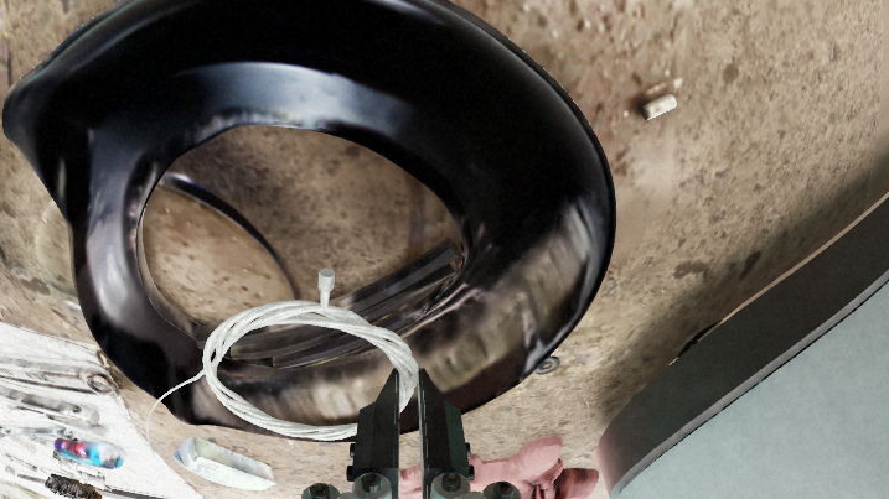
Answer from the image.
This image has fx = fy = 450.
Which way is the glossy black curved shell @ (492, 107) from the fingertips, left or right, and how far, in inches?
right 1.3 inches
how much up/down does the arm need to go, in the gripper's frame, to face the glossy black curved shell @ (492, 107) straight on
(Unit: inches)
up 3.9 inches
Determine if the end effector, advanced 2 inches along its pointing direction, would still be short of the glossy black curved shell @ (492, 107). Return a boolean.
false
